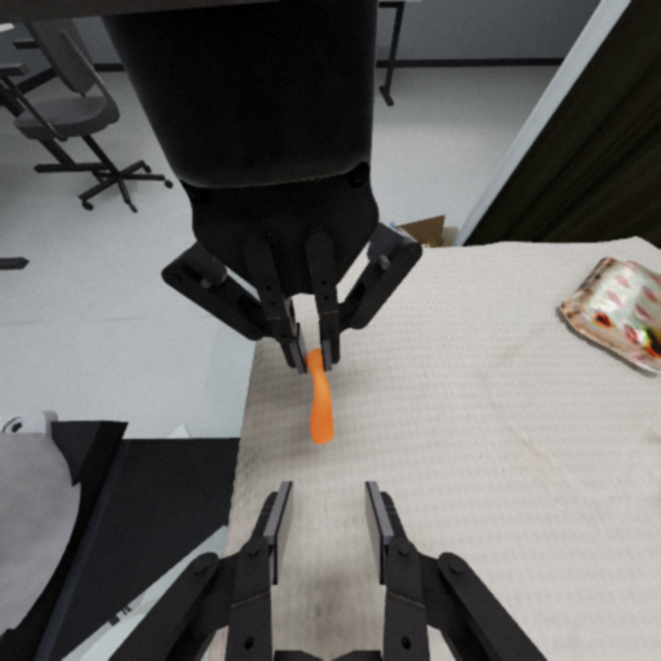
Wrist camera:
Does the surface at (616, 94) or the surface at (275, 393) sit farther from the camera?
The surface at (616, 94)
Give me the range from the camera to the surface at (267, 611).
About 0.063m
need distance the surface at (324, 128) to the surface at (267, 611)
About 0.141m
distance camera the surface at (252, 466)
About 0.188m
